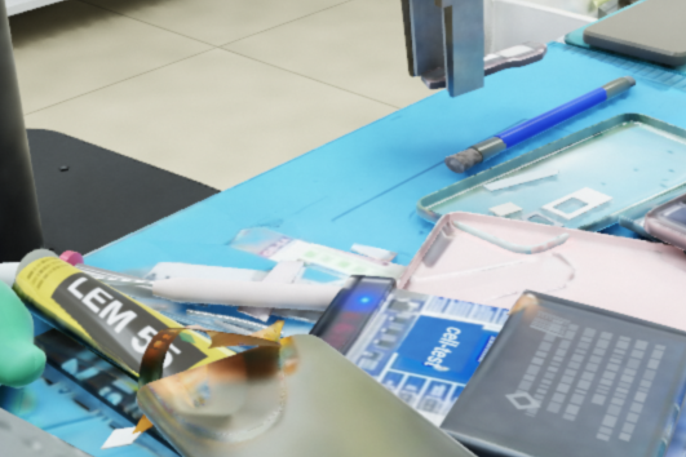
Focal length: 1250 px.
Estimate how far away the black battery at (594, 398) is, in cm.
41.3
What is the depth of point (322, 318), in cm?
46.4
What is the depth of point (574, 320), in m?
0.447
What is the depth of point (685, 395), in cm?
41.0
